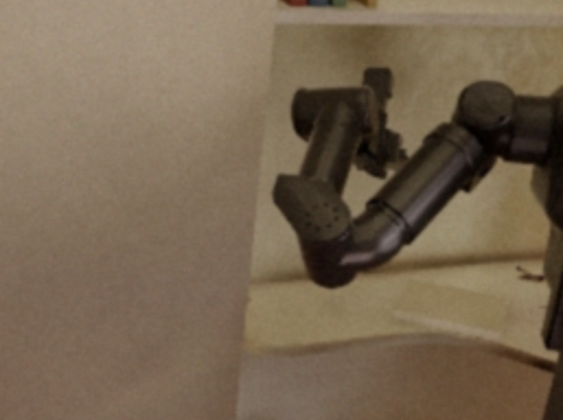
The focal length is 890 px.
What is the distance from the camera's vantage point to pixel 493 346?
1.724m

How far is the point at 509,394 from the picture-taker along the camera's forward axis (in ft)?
7.357

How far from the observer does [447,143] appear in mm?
1244

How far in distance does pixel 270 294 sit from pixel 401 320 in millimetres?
280

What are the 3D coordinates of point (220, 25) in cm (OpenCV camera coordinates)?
(-9.4, -28.4, 140.0)

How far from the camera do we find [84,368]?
5.225 feet

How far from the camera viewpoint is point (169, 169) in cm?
147.7

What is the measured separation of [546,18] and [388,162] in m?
0.398

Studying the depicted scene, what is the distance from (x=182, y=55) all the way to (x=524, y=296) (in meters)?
0.950

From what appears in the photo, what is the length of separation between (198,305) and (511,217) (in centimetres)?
80.3

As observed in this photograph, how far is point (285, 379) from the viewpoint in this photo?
79.14 inches

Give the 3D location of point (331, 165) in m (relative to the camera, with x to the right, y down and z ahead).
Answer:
(0.072, -0.063, 1.268)

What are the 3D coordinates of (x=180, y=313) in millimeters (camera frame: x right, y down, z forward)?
(-183, 189, 1603)

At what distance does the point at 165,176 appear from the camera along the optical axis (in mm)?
1480

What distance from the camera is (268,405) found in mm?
2026

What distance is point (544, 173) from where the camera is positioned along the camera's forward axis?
1.287 metres
